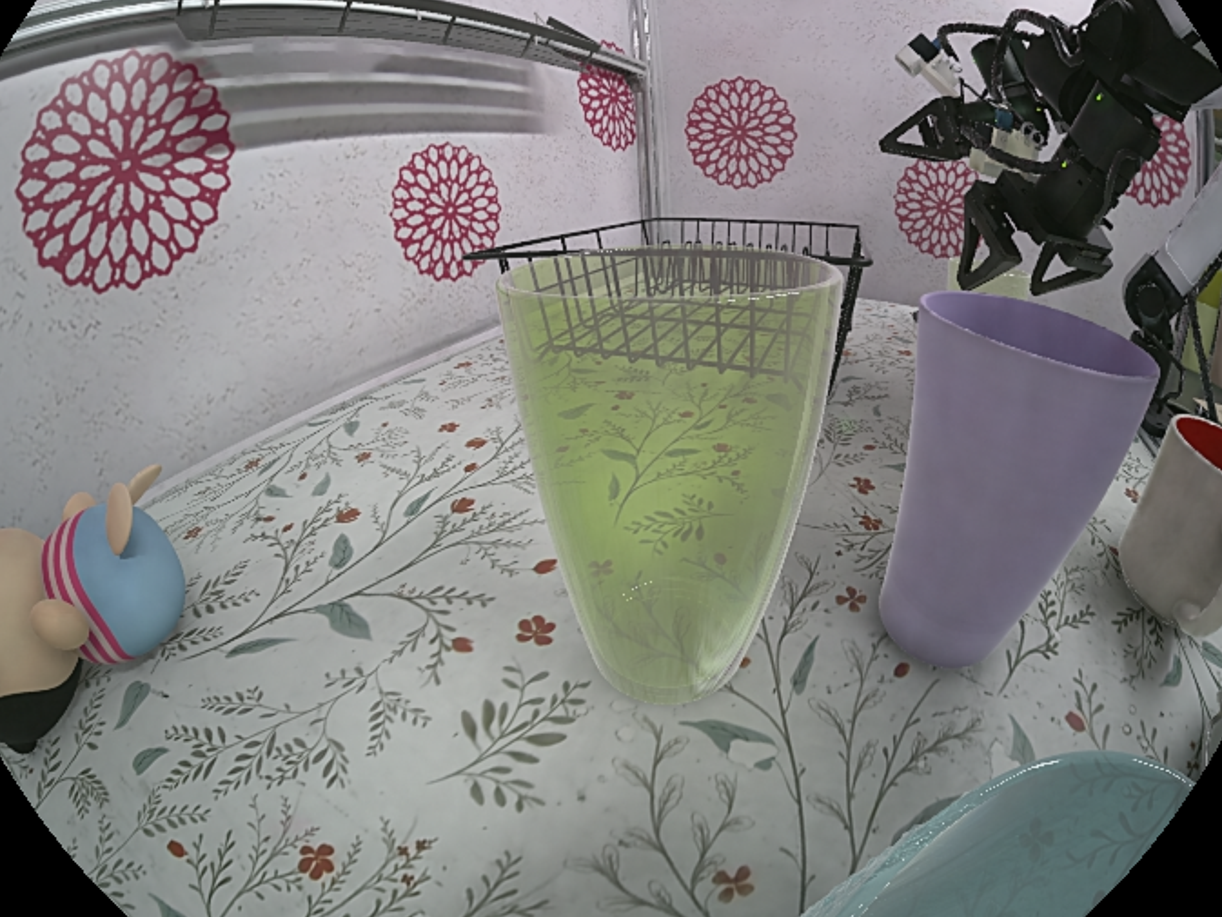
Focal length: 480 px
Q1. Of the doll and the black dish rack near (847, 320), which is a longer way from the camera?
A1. black dish rack

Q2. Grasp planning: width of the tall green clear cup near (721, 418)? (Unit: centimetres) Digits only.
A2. 6.7

